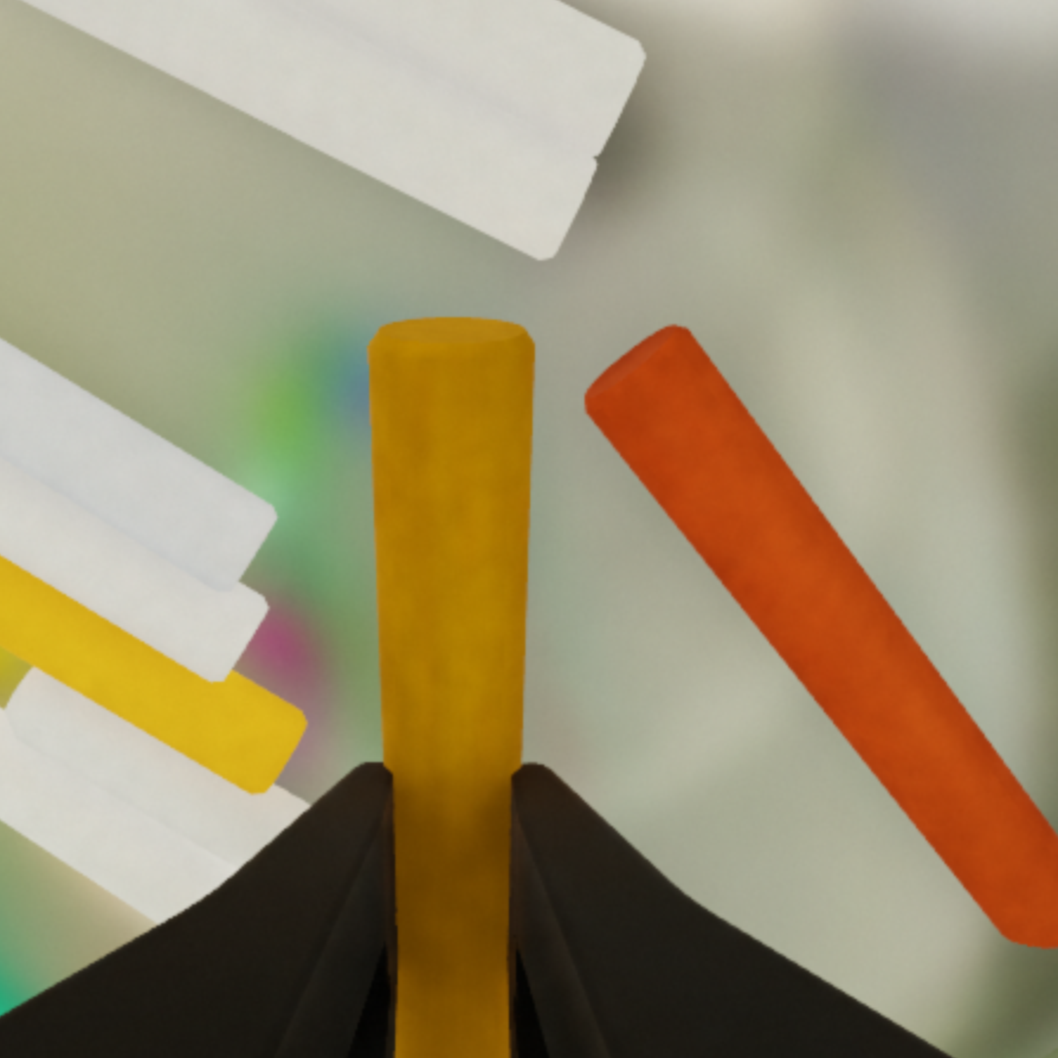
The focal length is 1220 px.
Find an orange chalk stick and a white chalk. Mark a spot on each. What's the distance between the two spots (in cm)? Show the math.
Orange chalk stick: pixel (983, 829), depth ≈ 11.5 cm
White chalk: pixel (29, 420), depth ≈ 10.6 cm
Gap in the image plane ≈ 9.4 cm
Depth gap = 11.5 - 10.6 = 0.9 cm
Distance = √(gap in the image plane² + depth gap²) = √(9.4² + 0.9²) = 9.4 cm
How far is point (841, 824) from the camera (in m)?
0.126
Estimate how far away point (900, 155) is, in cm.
10.3
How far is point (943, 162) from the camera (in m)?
0.103
